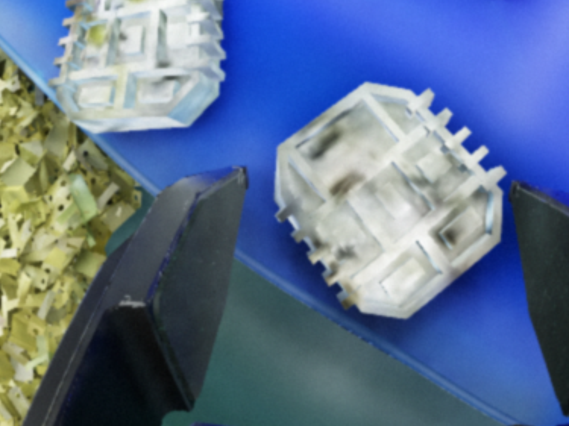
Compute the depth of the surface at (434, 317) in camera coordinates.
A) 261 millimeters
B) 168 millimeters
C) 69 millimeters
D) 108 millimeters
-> D) 108 millimeters
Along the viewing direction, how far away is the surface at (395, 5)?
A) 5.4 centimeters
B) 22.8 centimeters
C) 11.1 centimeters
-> C) 11.1 centimeters
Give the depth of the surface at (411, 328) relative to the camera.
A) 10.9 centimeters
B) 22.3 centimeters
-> A) 10.9 centimeters
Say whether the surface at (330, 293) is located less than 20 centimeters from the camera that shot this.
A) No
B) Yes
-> B) Yes
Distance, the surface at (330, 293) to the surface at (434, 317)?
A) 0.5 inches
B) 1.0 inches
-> B) 1.0 inches
